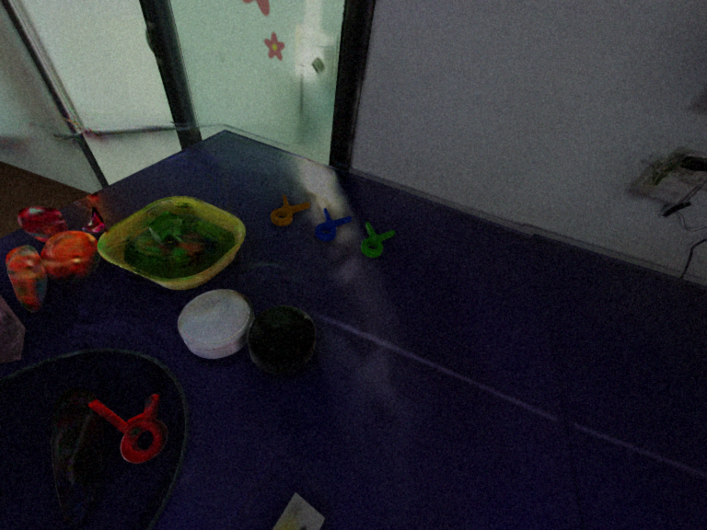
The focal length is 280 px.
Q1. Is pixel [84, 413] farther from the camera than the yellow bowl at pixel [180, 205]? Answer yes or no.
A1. no

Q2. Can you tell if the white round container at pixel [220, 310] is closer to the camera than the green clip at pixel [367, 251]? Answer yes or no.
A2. yes

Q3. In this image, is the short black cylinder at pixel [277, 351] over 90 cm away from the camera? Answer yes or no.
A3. no

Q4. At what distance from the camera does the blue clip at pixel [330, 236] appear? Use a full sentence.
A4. The estimated depth of the blue clip at pixel [330, 236] from the camera is 85.3 cm.

